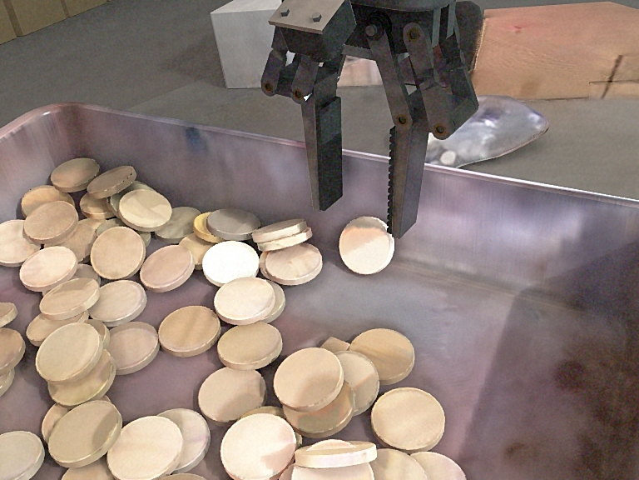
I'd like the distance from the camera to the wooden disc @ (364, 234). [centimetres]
Looks like 38.9 centimeters.
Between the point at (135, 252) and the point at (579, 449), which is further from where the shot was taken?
The farther one is the point at (135, 252).
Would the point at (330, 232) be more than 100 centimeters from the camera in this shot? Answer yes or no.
No.
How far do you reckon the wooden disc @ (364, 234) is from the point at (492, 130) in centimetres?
I get 145.5 centimeters.
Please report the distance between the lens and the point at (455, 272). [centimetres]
I'd estimate 38.3 centimeters.
